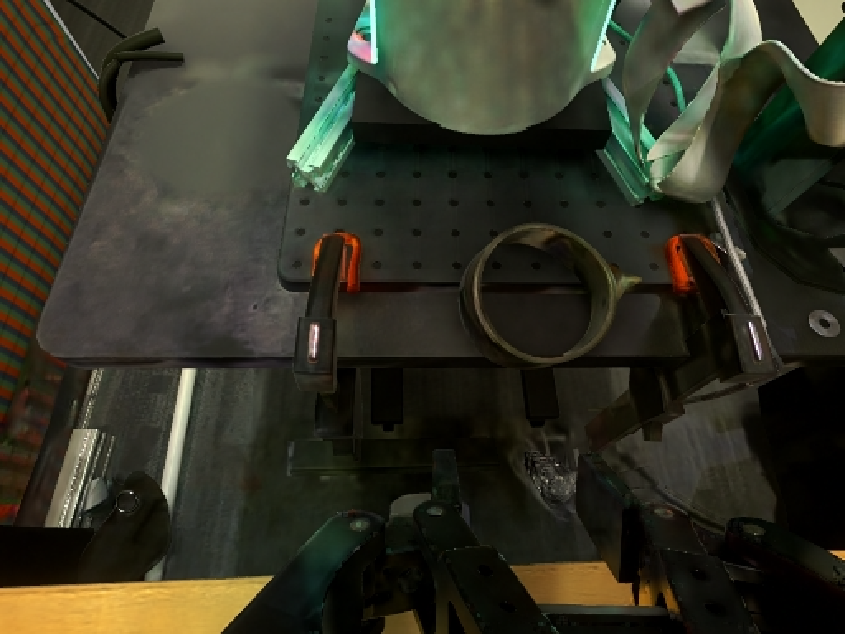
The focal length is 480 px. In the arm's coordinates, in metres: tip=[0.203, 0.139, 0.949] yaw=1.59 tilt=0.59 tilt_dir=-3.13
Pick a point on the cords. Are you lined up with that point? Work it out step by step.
Cords: pixel (136, 42)
Going straight down, the gripper lands at: (429, 548)
Gap right in the image ≈ -0.263 m
Gap up in the image ≈ 0.344 m
Image right, in the arm's axes = (cos(yaw), sin(yaw)) = (cos(1.59), sin(1.59)) = (-0.019, 1.000)
Image up, in the arm's axes = (-sin(yaw), cos(yaw)) = (-1.000, -0.019)
Move = gap right * image right + gap up * image up = -0.263 * (-0.019, 1.000) + 0.344 * (-1.000, -0.019) = (-0.339, -0.270) m
New position = tip + move = (0.203, 0.139) + (-0.339, -0.270) = (-0.136, -0.131) m
Distance to move = sqrt((-0.339)^2 + (-0.270)^2) = 0.433 m
Lined up (within 0.02 m)? 0.433 >= 0.02, so no
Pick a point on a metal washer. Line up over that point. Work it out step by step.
Metal washer: pixel (811, 317)
Going straight down, the gripper lands at: (429, 548)
Gap right in the image ≈ 0.217 m
Gap up in the image ≈ 0.115 m
Image right, in the arm's axes = (cos(yaw), sin(yaw)) = (cos(1.59), sin(1.59)) = (-0.019, 1.000)
Image up, in the arm's axes = (-sin(yaw), cos(yaw)) = (-1.000, -0.019)
Move = gap right * image right + gap up * image up = 0.217 * (-0.019, 1.000) + 0.115 * (-1.000, -0.019) = (-0.119, 0.215) m
New position = tip + move = (0.203, 0.139) + (-0.119, 0.215) = (0.084, 0.354) m
Distance to move = sqrt((-0.119)^2 + 0.215^2) = 0.246 m
Lined up before the move (within 0.02 m)? 0.246 >= 0.02, so no
